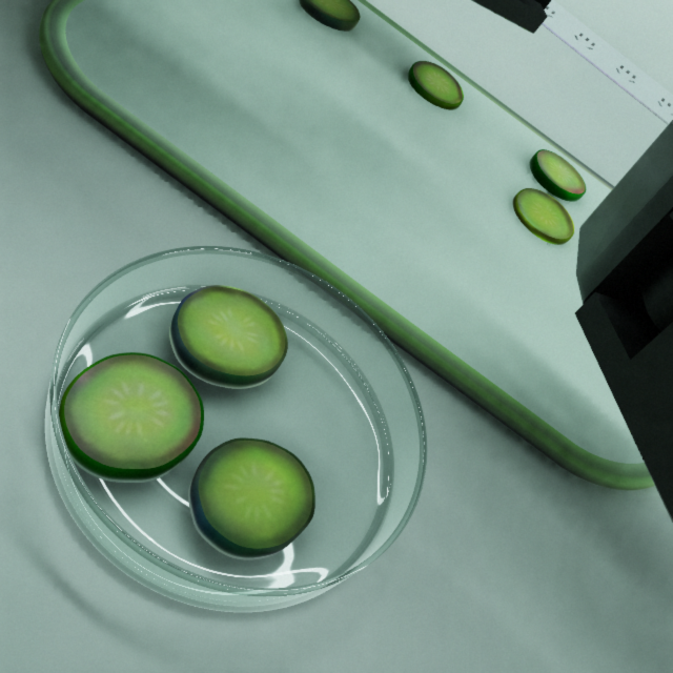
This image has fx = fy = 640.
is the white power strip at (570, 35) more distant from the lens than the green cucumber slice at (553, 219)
yes
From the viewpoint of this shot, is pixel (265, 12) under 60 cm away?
yes
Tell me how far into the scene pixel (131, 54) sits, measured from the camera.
23.9 cm
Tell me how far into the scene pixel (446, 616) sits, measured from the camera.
17.0 cm
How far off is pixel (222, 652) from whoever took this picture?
14.1 cm
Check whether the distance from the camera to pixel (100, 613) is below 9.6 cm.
no
